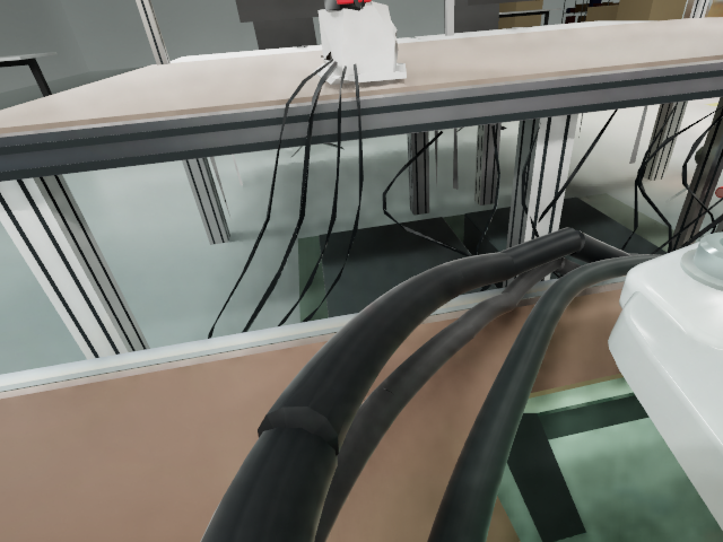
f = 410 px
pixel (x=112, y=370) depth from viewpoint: 137 mm
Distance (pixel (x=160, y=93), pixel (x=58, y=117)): 223 mm
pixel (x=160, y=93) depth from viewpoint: 849 mm
